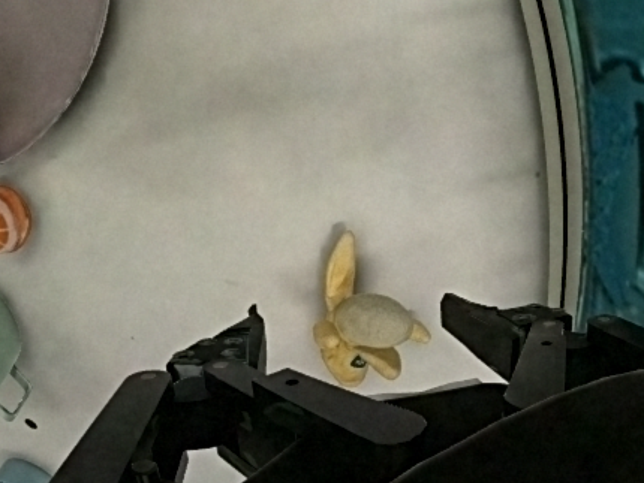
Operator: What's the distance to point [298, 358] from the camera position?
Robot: 355mm
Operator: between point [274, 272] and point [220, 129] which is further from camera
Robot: Point [274, 272]
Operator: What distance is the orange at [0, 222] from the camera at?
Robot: 245mm
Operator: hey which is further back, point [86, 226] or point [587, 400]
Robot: Point [86, 226]
